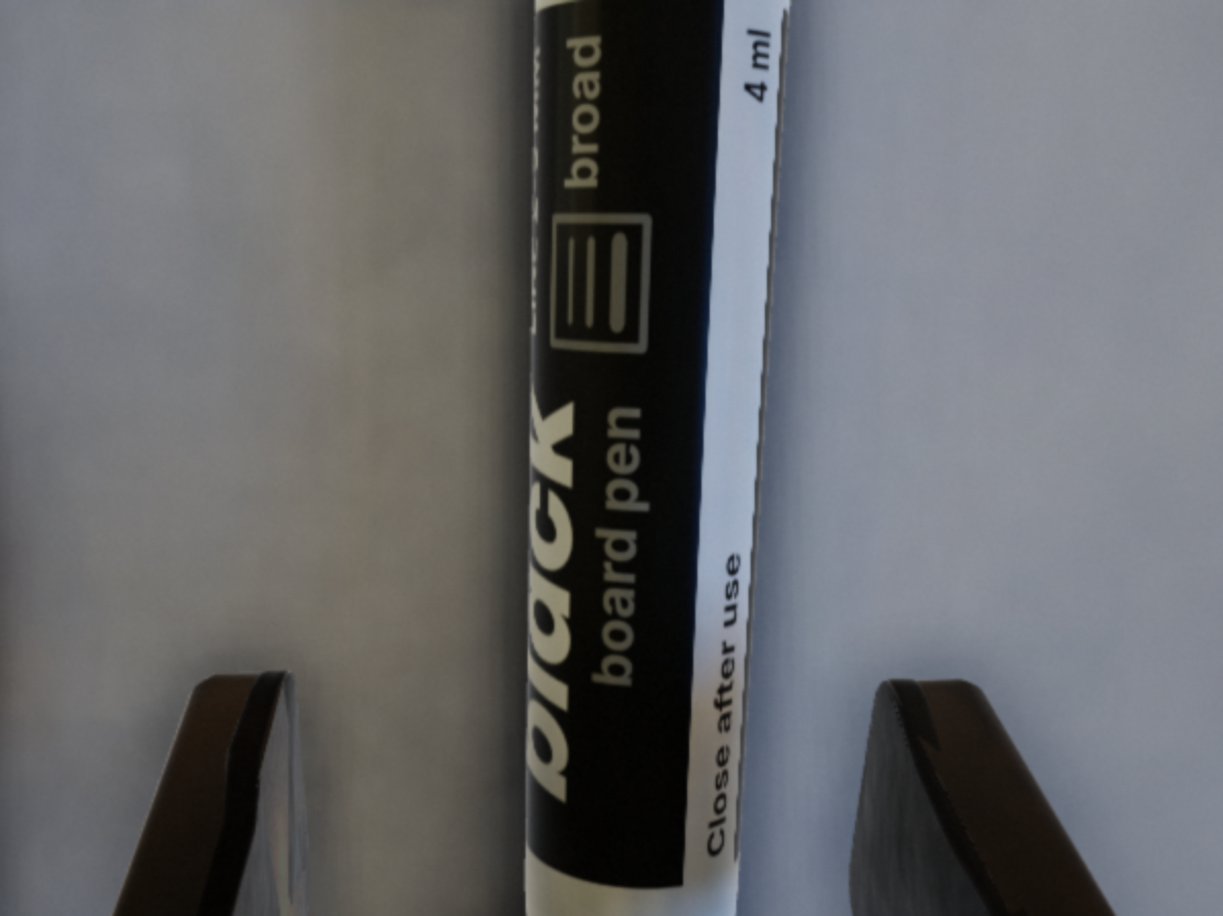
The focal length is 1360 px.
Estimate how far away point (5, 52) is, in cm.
10.9
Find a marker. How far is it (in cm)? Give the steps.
Pixel: (614, 720)
Edges: (530, 489), (760, 491)
Apparent span = sqrt((760 - 530)**2 + (491 - 489)**2) = 230 px
Real span ~ 1.7 cm
Distance from the camera = focal length * real span / apparent span = 1360 * 1.7 / 230 = 10.1 cm
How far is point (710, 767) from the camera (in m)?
0.102
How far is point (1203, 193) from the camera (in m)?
0.110
